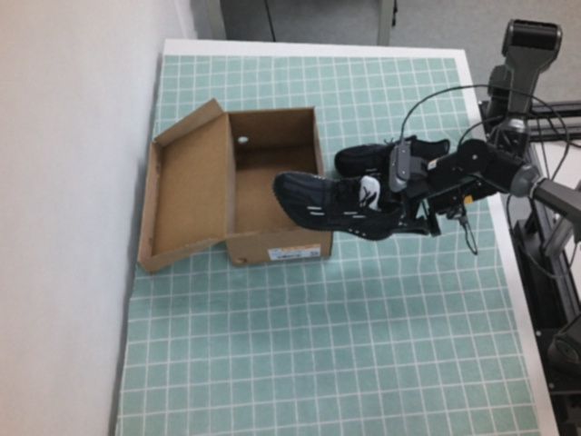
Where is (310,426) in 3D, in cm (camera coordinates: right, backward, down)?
(3.8, -118.3, 38.7)

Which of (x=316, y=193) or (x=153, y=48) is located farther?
(x=153, y=48)

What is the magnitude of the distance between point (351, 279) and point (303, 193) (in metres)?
0.263

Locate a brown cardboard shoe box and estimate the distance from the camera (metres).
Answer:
(195, 176), 1.406 metres

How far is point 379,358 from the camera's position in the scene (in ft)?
4.083

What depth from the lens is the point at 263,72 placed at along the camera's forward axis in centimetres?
166.4

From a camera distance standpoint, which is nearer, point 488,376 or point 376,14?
point 488,376

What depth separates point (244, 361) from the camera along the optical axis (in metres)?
1.256

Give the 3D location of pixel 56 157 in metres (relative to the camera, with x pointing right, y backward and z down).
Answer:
(-0.379, -1.034, -0.098)

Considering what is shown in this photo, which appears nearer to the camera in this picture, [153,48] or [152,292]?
[152,292]

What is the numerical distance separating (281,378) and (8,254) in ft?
1.913

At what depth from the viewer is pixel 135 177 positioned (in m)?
1.487

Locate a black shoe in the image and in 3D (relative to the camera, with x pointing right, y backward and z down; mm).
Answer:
(317,203), at (49, -1170, -28)

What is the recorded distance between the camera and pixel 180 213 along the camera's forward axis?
1387mm

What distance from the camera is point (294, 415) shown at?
1.196 meters

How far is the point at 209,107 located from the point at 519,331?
0.806 m

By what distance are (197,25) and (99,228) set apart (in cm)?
139.4

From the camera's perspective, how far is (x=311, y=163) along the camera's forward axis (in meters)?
1.498

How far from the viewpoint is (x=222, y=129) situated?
1.403 m
